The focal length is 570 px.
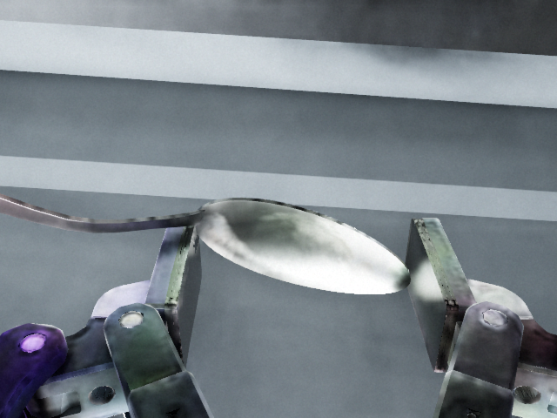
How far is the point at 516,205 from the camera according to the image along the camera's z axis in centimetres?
23.1

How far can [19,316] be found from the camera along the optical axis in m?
0.190

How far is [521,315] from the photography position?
0.423 feet

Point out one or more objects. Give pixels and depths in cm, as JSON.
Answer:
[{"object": "spoon", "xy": [271, 233], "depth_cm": 16.2}]

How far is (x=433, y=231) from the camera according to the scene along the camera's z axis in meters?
0.152

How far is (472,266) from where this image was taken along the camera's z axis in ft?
0.702

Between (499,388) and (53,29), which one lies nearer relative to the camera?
(499,388)

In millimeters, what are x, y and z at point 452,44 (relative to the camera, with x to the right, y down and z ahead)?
(39, -37, 129)

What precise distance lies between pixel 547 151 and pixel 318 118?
0.327 ft

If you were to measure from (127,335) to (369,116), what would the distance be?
0.170 metres

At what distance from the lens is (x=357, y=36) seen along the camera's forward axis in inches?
5.05

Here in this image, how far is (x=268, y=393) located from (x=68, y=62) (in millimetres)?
169

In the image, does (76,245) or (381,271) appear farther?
(76,245)

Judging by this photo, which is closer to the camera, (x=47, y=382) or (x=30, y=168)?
(x=47, y=382)

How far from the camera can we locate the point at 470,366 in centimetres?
10.9

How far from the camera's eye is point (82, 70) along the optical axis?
257mm

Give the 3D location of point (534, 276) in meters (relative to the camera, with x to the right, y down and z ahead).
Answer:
(0.095, 0.025, 0.213)

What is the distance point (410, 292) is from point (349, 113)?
0.377 ft
